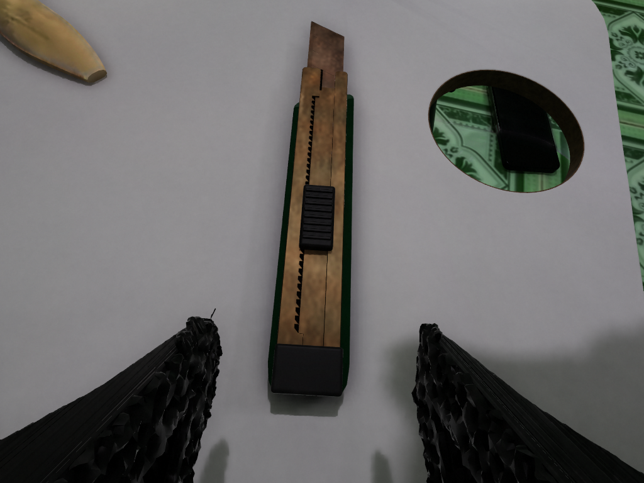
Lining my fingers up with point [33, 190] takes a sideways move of 12.2 centimetres to the left.
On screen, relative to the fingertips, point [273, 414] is lower.
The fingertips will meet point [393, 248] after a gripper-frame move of 3.1 centimetres to the right, 1.6 centimetres down and 7.3 centimetres forward.
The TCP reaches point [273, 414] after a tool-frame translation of 1.6 centimetres to the left, 5.1 centimetres down and 1.8 centimetres forward.
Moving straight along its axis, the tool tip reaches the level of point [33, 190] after 8.4 centimetres.
